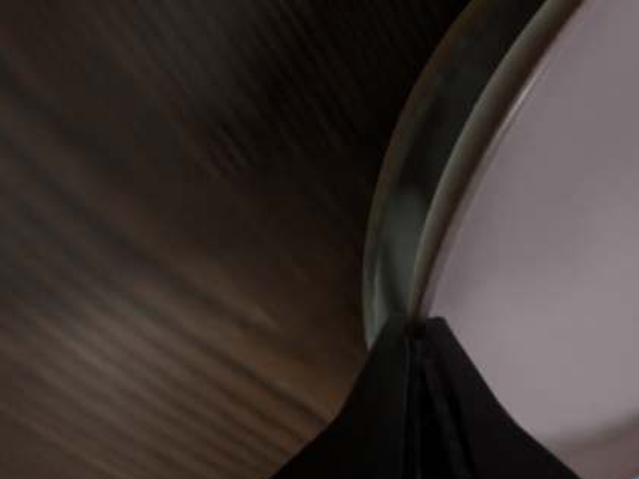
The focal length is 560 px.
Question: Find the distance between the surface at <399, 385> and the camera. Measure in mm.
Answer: 70

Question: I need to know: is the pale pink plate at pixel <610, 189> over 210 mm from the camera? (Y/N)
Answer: N

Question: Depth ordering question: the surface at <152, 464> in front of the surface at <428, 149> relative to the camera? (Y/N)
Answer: N

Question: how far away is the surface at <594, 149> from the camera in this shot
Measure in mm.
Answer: 98

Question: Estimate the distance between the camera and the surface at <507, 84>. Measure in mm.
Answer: 69

